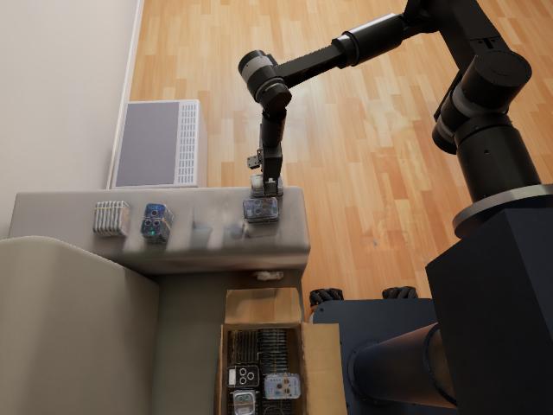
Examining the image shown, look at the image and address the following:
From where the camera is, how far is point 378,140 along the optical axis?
194.0 centimetres

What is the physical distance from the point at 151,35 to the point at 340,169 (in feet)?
5.045

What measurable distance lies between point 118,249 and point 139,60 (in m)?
1.675

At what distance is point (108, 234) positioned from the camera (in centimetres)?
91.2

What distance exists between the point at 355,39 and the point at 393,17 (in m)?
0.094

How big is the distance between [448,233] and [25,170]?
5.755ft

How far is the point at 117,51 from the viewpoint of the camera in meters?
1.897

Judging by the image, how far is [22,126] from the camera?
1.072 meters

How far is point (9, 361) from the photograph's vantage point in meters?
0.611

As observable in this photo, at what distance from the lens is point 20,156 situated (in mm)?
1056

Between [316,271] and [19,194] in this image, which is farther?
[316,271]

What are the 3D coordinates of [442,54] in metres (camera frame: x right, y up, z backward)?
(1.096, 1.005, -2.280)

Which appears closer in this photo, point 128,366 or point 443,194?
point 128,366

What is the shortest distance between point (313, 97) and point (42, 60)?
1.357m

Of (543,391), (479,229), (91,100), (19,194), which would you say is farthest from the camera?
(91,100)

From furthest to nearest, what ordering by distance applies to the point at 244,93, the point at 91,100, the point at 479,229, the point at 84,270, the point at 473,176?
1. the point at 244,93
2. the point at 91,100
3. the point at 84,270
4. the point at 473,176
5. the point at 479,229

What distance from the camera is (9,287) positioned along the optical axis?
66.4cm

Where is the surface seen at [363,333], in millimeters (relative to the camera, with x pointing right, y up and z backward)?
(303, -439, -1209)

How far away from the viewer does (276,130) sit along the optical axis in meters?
0.676

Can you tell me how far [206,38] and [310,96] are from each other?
2.700ft

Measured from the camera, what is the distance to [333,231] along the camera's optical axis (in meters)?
1.679

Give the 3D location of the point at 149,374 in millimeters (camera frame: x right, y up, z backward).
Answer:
(-354, -465, -962)
